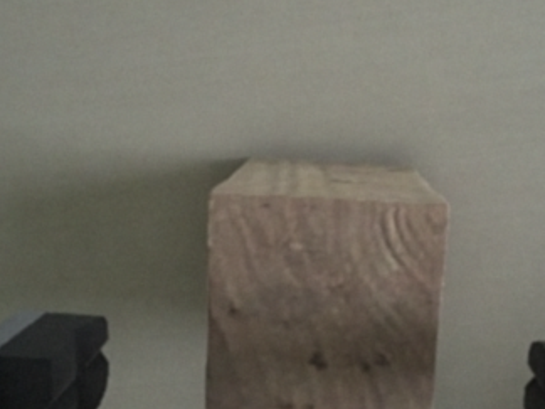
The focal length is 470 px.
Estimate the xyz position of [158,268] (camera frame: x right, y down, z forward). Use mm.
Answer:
(-35, 19, 159)

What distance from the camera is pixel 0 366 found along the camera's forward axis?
78 mm

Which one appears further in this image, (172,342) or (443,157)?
(172,342)

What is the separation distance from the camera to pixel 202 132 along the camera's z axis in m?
0.146

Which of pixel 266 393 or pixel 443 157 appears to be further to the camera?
pixel 443 157

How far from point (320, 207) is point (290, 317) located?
0.025 m

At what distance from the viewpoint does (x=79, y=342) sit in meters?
0.087

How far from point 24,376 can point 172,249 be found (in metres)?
0.080

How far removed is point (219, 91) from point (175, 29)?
23 mm

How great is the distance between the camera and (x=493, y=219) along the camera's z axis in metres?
0.141

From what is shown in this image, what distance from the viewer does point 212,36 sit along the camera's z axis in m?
0.139

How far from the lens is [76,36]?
144mm

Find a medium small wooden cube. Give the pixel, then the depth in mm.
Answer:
(354, 324), 101 mm

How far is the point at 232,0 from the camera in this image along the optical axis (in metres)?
0.135

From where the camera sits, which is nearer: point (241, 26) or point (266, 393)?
point (266, 393)

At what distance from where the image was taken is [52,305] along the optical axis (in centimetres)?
16.7

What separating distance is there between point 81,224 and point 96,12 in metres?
0.066

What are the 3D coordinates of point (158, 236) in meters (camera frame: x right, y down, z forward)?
(-0.035, 0.009, 0.157)
